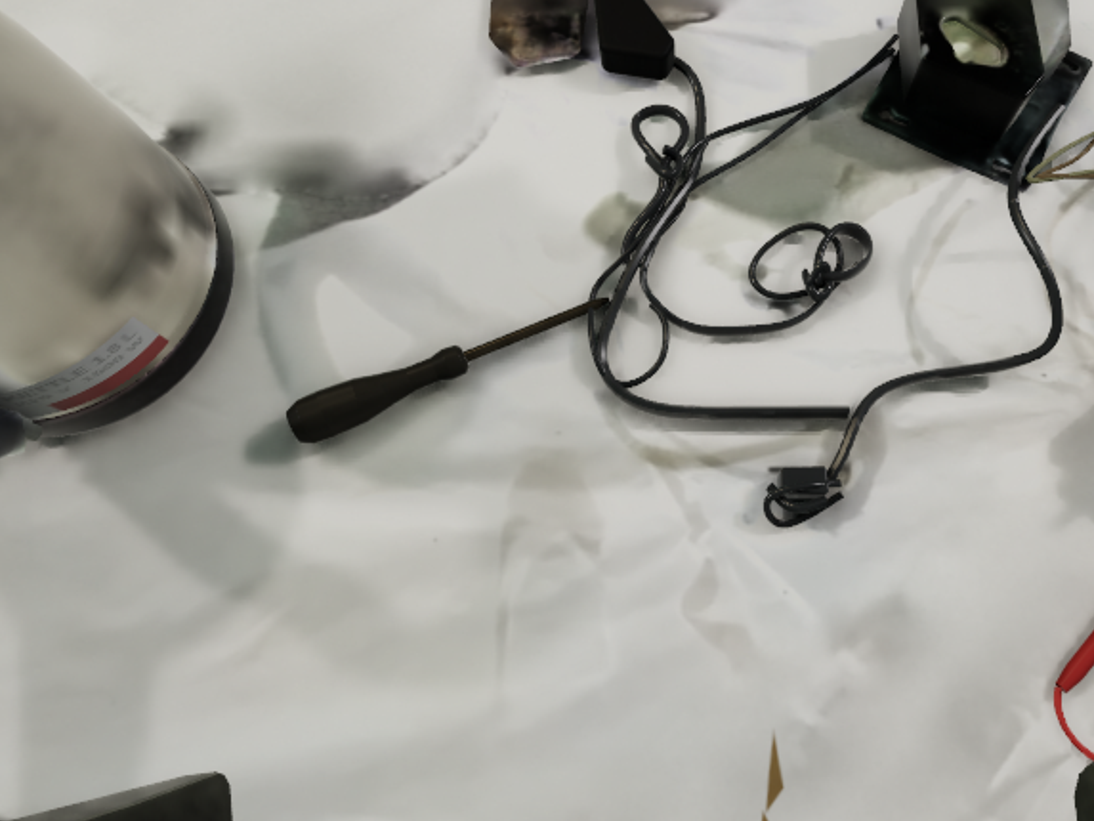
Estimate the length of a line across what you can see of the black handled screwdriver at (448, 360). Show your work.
True span ≈ 15.8 cm
Opposite edges: (290, 428), (596, 297)
Span in the image = √((596 - 290)² + (428 - 297)²) = 333 px
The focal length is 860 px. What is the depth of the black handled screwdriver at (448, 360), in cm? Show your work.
Distance = focal length × true span / span in the image = 860 × 15.8 / 333 = 40.8 cm
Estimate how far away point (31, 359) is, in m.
0.360
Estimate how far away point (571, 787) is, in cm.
37.0
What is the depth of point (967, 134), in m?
0.478
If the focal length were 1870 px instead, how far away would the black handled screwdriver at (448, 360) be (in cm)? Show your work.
Distance = focal length × true span / span in the image = 1870 × 15.8 / 333 = 88.7 cm
